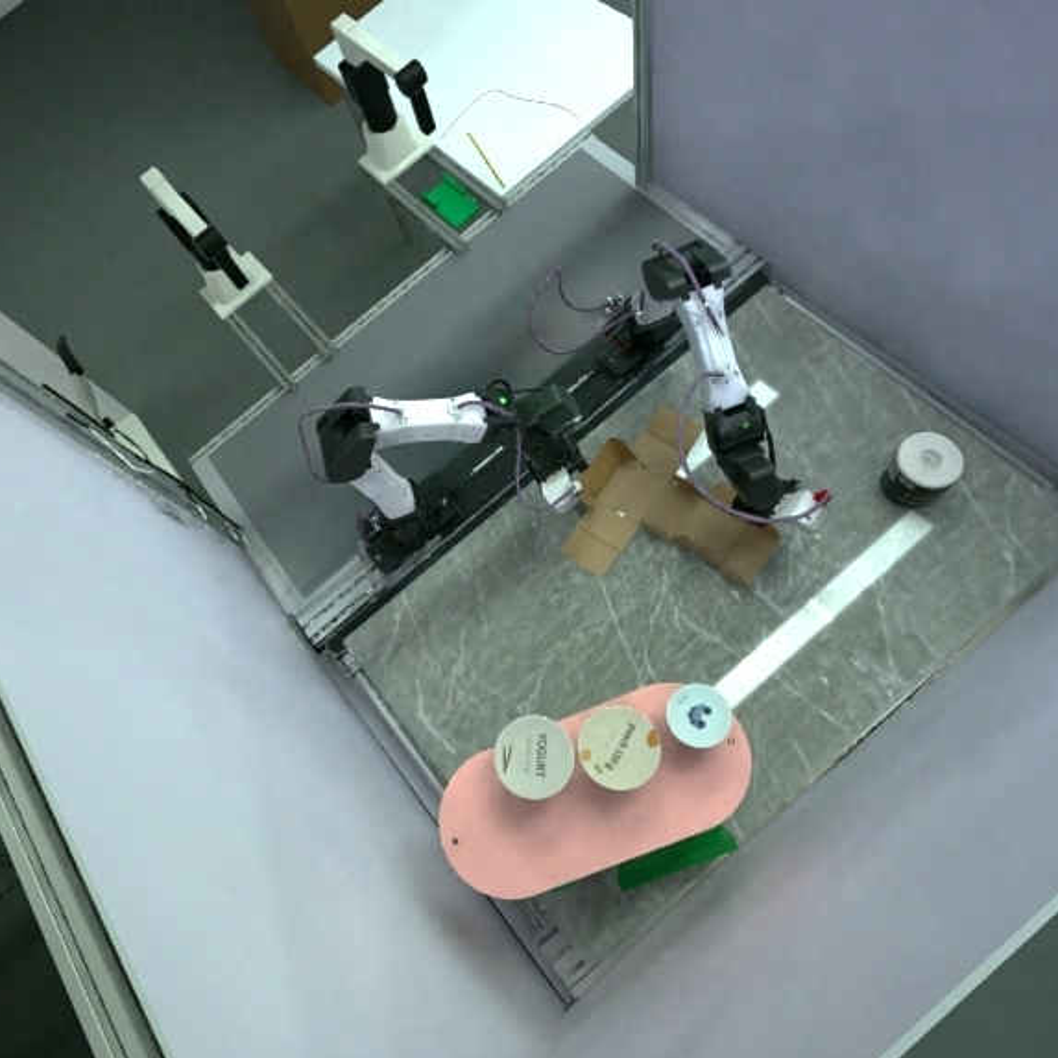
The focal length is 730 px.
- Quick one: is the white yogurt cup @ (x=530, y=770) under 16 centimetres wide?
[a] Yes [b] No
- [a]
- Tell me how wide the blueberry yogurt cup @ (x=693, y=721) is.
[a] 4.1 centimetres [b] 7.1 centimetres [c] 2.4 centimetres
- [b]
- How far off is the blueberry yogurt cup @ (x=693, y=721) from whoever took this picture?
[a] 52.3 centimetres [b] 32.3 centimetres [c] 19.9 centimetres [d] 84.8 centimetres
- [d]
